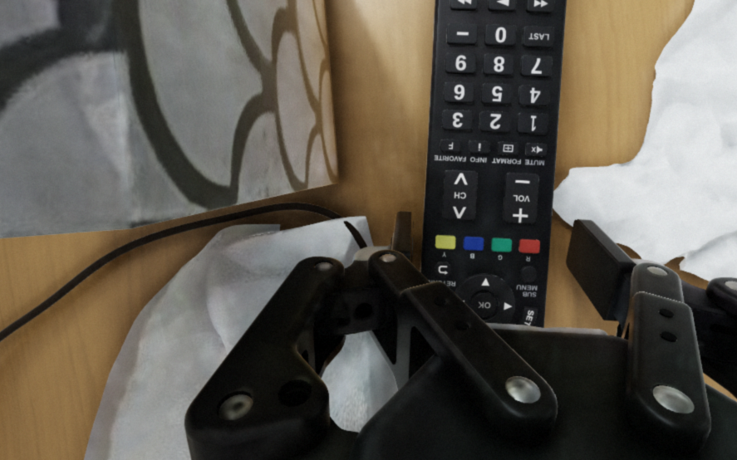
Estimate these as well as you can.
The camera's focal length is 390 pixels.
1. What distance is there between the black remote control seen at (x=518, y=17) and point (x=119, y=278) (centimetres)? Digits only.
21
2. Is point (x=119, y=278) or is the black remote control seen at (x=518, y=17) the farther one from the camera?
point (x=119, y=278)
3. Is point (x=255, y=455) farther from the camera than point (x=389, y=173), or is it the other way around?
point (x=389, y=173)
